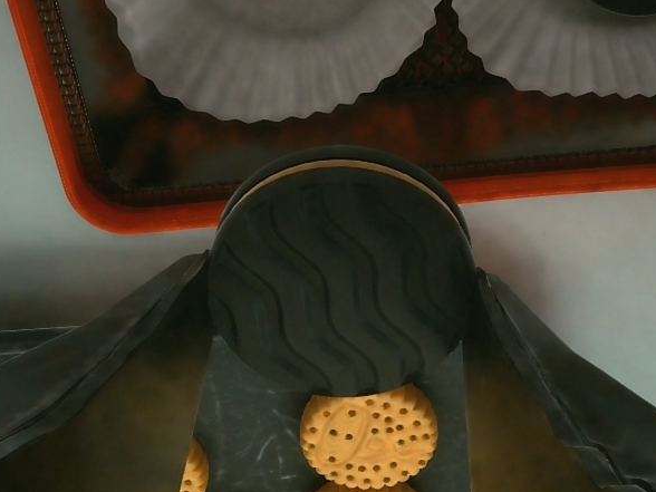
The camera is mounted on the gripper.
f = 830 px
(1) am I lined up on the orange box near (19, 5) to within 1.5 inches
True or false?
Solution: False.
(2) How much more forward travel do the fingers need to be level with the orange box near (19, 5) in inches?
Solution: 2.1 inches.
